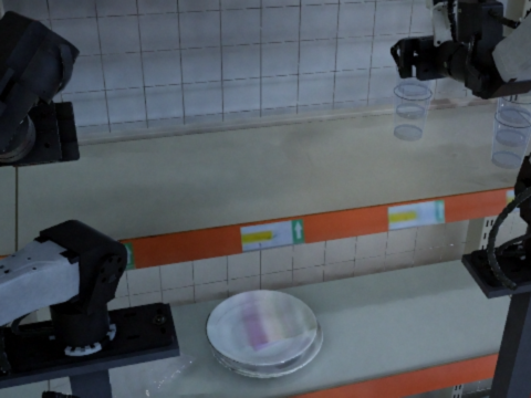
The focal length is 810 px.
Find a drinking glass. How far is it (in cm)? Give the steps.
Pixel: (502, 148)
Edge pixels: (492, 138), (527, 145)
Size in the image = √((527 − 492)² + (145 − 138)²) = 36 px
Actual size ≈ 5.9 cm
Distance = focal length × actual size ÷ size in the image = 810 × 5.9 ÷ 36 = 132.8 cm
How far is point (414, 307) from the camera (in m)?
1.634
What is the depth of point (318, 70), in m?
1.480
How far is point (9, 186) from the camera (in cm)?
123.2
